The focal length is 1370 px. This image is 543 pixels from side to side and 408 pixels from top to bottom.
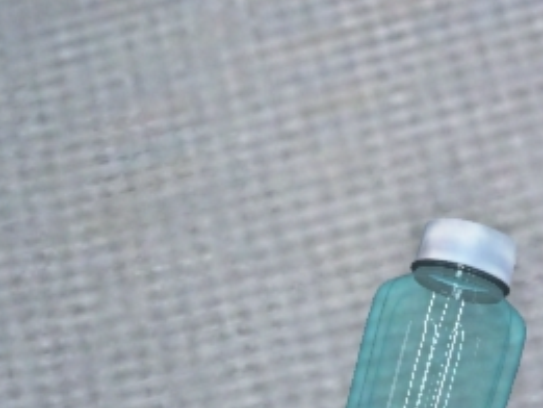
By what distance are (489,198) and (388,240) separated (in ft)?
0.151

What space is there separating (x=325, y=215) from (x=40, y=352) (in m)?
0.131

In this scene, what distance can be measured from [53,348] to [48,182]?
0.240 ft

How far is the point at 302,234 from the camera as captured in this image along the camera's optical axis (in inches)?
22.55

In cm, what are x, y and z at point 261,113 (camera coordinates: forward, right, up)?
(59.2, -0.4, 3.9)

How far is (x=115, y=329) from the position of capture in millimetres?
572

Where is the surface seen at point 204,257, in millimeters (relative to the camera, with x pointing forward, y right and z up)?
(576, -28, -22)

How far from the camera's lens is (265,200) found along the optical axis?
1.902ft

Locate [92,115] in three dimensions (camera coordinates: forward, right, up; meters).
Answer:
(0.603, -0.077, 0.038)

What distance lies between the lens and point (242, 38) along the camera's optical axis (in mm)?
604

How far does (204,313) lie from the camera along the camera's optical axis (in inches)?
22.39

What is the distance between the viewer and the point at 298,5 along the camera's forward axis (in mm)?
605

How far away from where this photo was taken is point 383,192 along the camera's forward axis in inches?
22.57

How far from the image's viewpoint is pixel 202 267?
575 mm

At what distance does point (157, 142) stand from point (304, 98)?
0.066 m

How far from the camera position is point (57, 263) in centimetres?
58.5

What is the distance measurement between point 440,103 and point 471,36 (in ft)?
0.110
